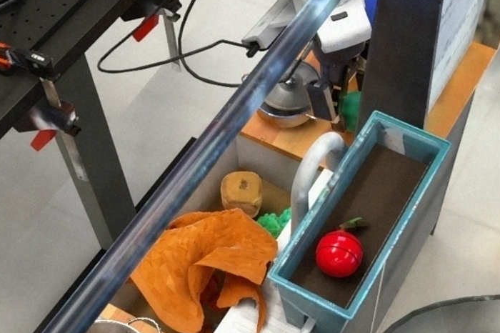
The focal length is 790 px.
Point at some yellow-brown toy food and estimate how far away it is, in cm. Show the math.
Position in the image: (244, 195)
Opposite edges: (221, 195), (261, 195)
Size in pixels = 261 - 221 = 40 px
Real size ≈ 5.8 cm
Depth = focal length * real size / size in pixels = 790 * 5.8 / 40 = 114.5 cm
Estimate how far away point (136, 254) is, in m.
0.466
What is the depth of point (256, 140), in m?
1.161
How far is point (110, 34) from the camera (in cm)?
208.3
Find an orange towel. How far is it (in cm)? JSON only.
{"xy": [188, 242], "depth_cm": 101.2}
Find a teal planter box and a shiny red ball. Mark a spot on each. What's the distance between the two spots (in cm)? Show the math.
Teal planter box: pixel (410, 158), depth ≈ 95.8 cm
Shiny red ball: pixel (342, 261), depth ≈ 84.6 cm
Gap across the image ≈ 14.9 cm
Depth gap = 95.8 - 84.6 = 11.2 cm
Distance = sqrt(gap across the image^2 + depth gap^2) = sqrt(14.9^2 + 11.2^2) = 18.6 cm
